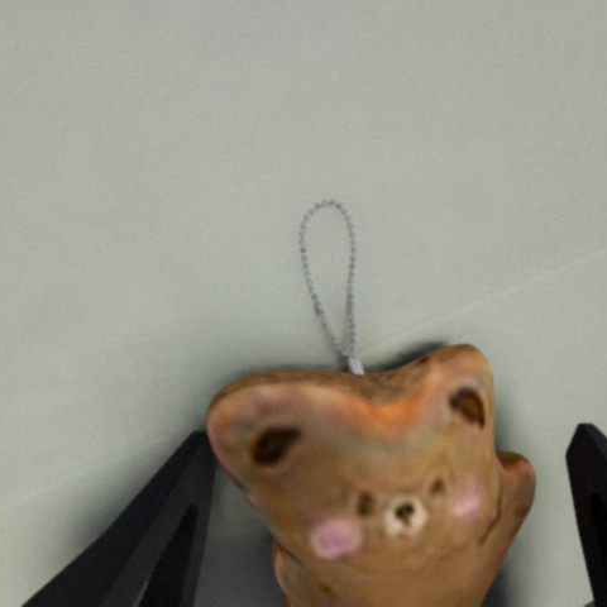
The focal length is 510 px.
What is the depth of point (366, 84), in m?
0.146
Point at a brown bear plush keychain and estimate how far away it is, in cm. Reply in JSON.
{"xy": [390, 474], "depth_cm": 11.8}
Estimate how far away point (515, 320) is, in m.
0.165
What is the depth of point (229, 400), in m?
0.119
